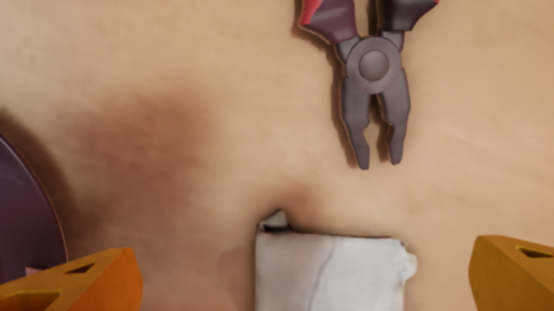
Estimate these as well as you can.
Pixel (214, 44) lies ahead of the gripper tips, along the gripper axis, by 12.9 cm.
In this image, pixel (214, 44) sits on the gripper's left.
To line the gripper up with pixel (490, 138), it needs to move 11.3 cm right.
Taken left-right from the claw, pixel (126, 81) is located 8.3 cm left.
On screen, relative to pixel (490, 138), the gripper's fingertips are lower.
